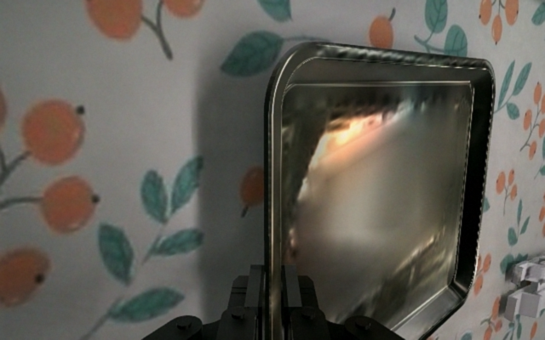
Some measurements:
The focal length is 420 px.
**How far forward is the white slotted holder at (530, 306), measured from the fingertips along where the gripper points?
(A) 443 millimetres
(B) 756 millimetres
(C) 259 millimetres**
C

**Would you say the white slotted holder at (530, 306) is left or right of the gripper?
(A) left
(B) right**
B

